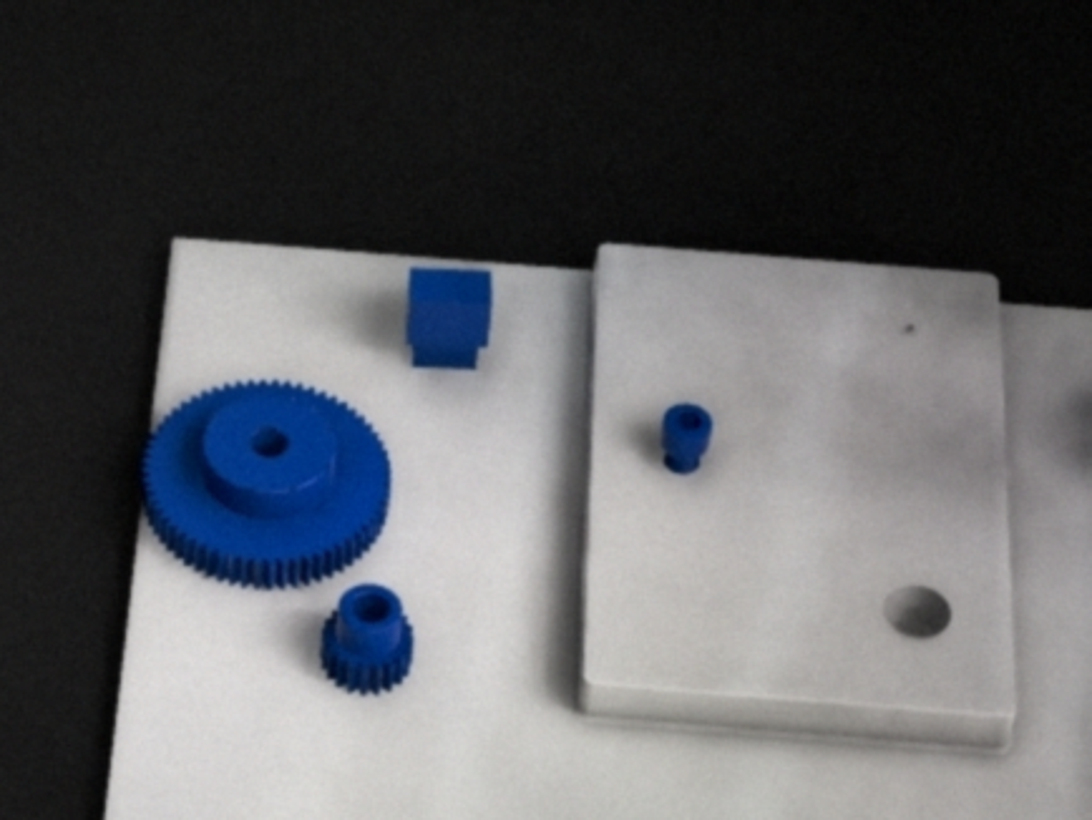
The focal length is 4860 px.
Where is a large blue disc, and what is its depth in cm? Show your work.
Position in the image: (222, 494)
Edges: (144, 485), (390, 485)
Size in pixels = 390 - 144 = 246 px
Actual size ≈ 6.2 cm
Depth = focal length · actual size / size in pixels = 4860 · 6.2 / 246 = 122.5 cm
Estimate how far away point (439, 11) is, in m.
1.358
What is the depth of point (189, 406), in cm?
123.3
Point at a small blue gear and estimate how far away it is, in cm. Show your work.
Position in the image: (383, 650)
Edges: (366, 583), (366, 693)
Size in pixels = 693 - 583 = 110 px
Actual size ≈ 2.7 cm
Depth = focal length · actual size / size in pixels = 4860 · 2.7 / 110 = 119.3 cm
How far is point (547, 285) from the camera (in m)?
1.280
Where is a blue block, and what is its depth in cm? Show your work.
Position in the image: (439, 333)
Edges: (405, 317), (490, 320)
Size in pixels = √((490 - 405)² + (320 - 317)²) = 85 px
Actual size ≈ 2.2 cm
Depth = focal length · actual size / size in pixels = 4860 · 2.2 / 85 = 125.8 cm
